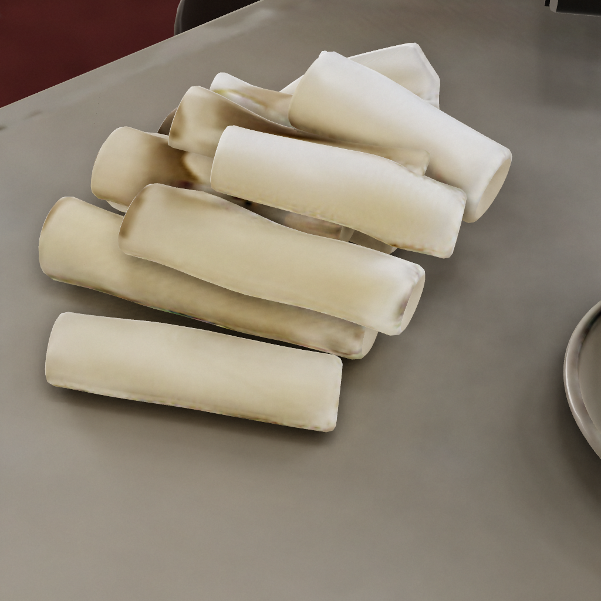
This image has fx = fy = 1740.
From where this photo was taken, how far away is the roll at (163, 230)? Around 43.1 cm.
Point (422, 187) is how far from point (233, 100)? roughly 6.2 cm
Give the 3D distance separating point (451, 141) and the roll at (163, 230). 7.8 cm or so.
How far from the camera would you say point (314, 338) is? Point (314, 338) sits about 44.9 cm away.
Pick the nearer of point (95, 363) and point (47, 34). The nearer one is point (95, 363).
